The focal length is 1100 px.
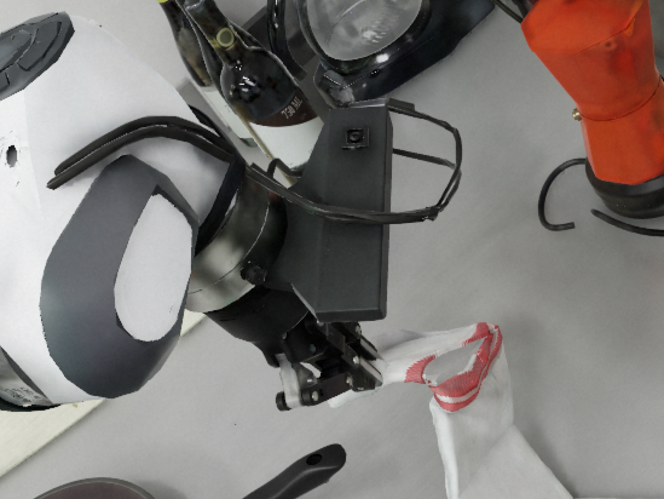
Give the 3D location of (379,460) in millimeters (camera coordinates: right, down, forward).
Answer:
(44, 196, 1014)

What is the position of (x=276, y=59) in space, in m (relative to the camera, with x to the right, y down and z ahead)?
(-0.060, -0.202, 1.181)

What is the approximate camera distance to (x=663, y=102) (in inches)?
38.59

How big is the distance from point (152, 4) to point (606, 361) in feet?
2.52

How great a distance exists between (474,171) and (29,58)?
77.9 cm

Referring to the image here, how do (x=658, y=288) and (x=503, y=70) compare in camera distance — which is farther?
(x=503, y=70)

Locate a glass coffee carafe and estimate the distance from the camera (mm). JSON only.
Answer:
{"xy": [356, 0], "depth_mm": 1325}

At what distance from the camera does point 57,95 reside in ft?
1.60

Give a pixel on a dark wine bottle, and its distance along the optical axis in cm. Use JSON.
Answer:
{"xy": [272, 91], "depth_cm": 117.2}

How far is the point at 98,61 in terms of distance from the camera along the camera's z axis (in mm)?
505

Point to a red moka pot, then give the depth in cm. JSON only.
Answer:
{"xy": [592, 36], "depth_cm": 90.1}

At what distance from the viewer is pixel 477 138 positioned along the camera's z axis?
124.6 centimetres

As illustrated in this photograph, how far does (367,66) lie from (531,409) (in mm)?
564

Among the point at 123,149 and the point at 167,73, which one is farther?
the point at 167,73

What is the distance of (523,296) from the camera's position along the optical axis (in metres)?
1.06

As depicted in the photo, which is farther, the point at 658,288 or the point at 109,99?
the point at 658,288

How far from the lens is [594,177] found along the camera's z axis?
105.1 cm

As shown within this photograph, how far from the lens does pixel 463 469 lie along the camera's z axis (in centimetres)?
77.2

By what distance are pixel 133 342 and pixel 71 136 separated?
0.10m

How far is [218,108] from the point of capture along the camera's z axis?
1423 millimetres
